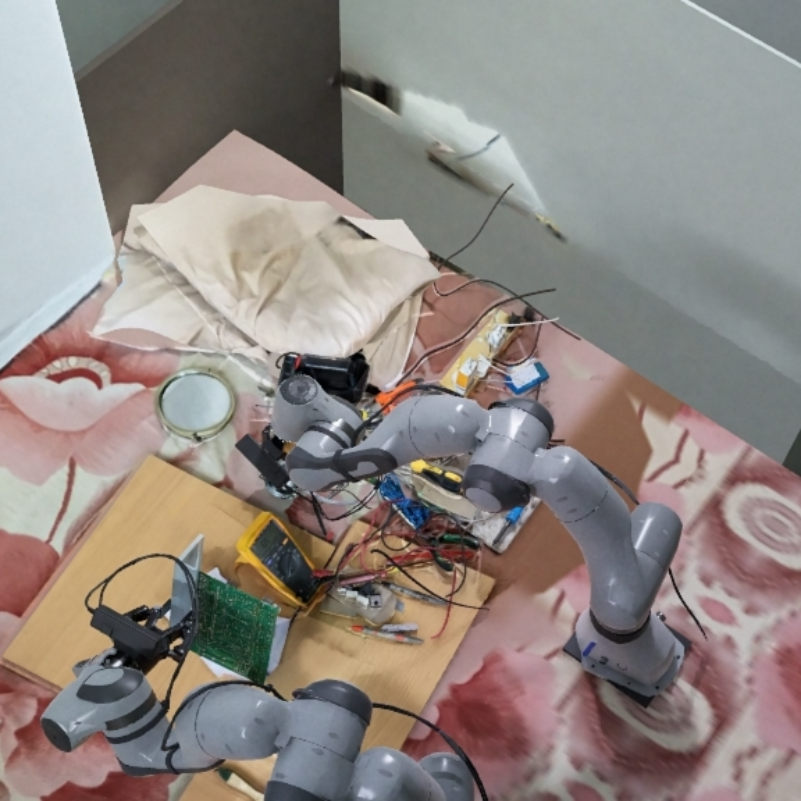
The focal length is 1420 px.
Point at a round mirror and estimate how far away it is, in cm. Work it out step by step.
Location: (200, 419)
Endpoints: (170, 430), (222, 379)
Span in the image = sqrt((222 - 170)**2 + (430 - 379)**2) = 73 px
Actual span ~ 16.2 cm
Distance = focal length * actual span / span in the image = 1420 * 16.2 / 73 = 315.1 cm
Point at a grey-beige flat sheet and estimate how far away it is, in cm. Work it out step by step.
Location: (346, 609)
Endpoints: (332, 585), (387, 619)
Span in the image = sqrt((387 - 332)**2 + (619 - 585)**2) = 65 px
Actual span ~ 13.3 cm
Distance = focal length * actual span / span in the image = 1420 * 13.3 / 65 = 290.6 cm
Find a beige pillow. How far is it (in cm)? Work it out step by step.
Location: (346, 282)
Endpoints: (167, 202), (381, 323)
Span in the image = sqrt((381 - 167)**2 + (323 - 202)**2) = 246 px
Actual span ~ 56.6 cm
Distance = focal length * actual span / span in the image = 1420 * 56.6 / 246 = 326.7 cm
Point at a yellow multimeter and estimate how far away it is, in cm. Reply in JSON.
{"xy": [262, 549], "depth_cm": 273.3}
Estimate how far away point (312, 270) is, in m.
3.111
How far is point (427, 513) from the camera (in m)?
2.950
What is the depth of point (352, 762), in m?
2.059
